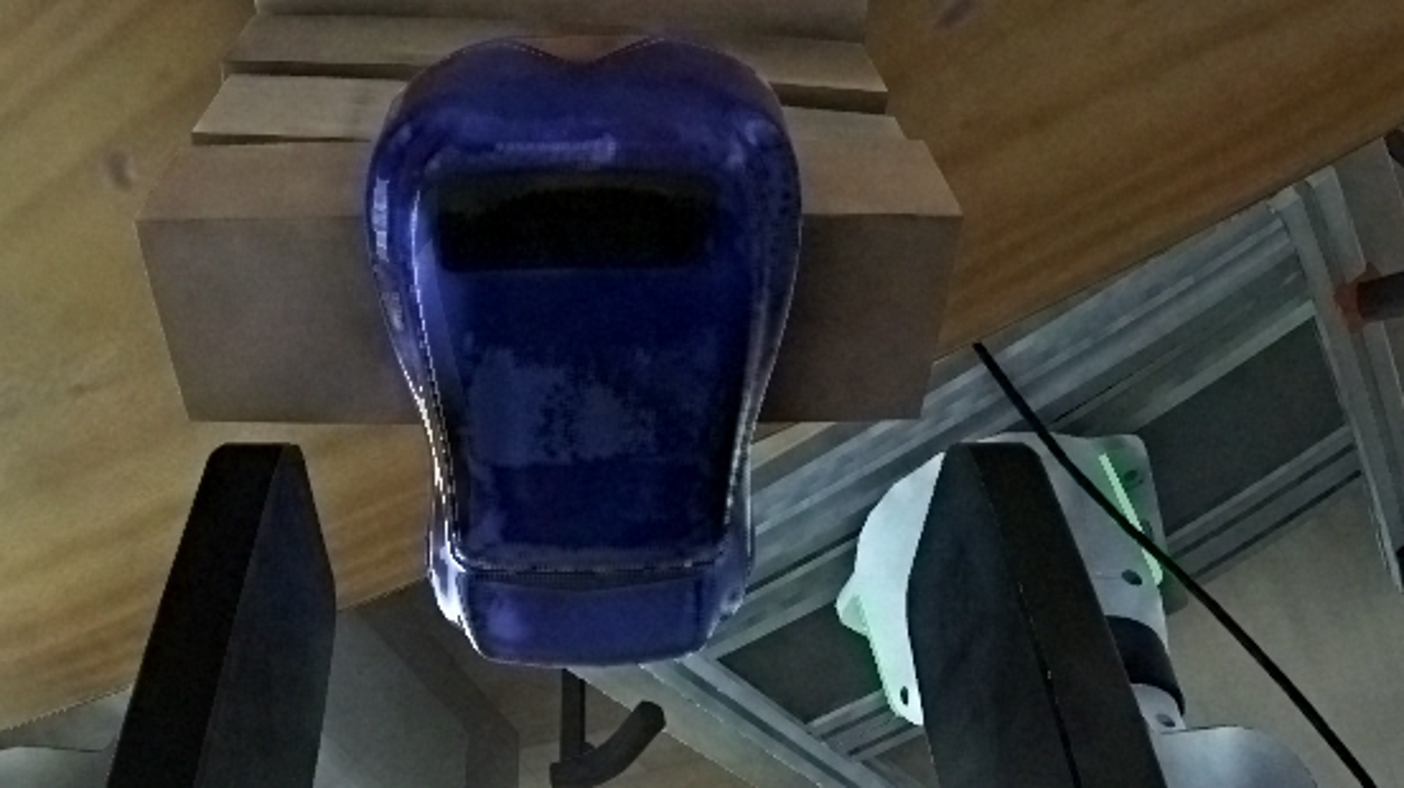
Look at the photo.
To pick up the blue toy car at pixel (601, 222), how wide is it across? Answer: It measures about 0.029 m.
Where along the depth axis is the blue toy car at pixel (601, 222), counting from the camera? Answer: Depth: 0.072 m.
